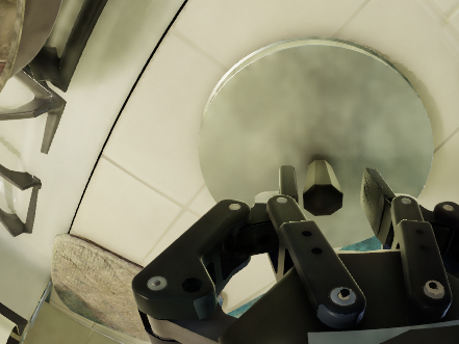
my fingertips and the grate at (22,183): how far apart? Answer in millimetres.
About 275 mm
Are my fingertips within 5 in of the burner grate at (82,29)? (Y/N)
N
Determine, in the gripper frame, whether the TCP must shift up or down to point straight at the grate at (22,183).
Down
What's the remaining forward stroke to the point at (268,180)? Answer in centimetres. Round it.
About 3 cm
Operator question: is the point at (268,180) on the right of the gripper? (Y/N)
N
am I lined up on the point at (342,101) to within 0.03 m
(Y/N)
N
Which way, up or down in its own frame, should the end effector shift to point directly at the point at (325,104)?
Up
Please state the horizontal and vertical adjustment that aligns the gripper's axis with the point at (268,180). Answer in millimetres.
33 mm to the left; 11 mm down
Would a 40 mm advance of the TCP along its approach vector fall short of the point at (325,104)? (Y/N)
N
